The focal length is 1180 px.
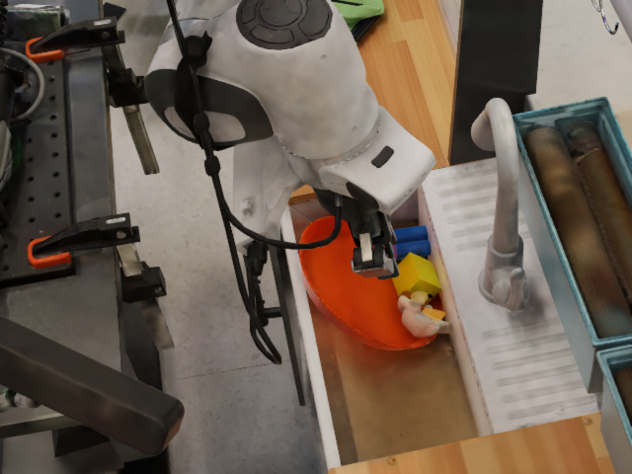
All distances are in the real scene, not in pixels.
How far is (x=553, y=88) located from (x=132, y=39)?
810 mm

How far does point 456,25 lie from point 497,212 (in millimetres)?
358

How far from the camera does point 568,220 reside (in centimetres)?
107.4

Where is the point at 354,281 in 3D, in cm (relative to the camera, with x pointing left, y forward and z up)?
(-4.2, 129.9, -5.0)

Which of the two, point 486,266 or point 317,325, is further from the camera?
point 317,325

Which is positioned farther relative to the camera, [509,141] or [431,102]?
[431,102]

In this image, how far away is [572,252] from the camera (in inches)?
41.70

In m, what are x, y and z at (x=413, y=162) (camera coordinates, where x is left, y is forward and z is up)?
(-0.079, 0.960, 0.061)

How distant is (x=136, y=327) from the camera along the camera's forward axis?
181.5cm

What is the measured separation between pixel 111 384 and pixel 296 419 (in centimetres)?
105.0

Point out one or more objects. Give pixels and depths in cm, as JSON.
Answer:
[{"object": "faucet lever", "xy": [517, 279], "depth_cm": 110.9}, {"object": "gray faucet", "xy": [497, 129], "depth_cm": 106.3}, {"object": "pale pink toy", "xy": [411, 317], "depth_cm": 127.5}]

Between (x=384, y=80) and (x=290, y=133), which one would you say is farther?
(x=384, y=80)

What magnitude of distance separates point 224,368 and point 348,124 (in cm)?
97.4

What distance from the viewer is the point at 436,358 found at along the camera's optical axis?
1.287m

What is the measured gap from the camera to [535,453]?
1.112 metres

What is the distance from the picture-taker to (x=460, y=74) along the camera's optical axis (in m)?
1.197

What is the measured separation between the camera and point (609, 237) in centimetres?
106.5

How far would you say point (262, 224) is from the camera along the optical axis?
0.992 m
